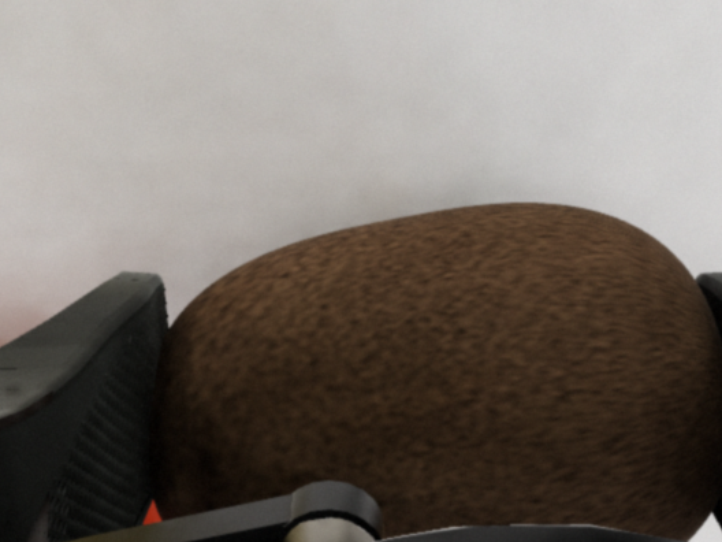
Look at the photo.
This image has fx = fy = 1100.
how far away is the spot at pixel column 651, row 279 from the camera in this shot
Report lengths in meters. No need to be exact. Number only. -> 0.13
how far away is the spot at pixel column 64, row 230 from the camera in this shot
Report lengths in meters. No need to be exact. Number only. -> 0.19
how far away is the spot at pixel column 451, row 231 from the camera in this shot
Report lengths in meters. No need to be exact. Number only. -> 0.14
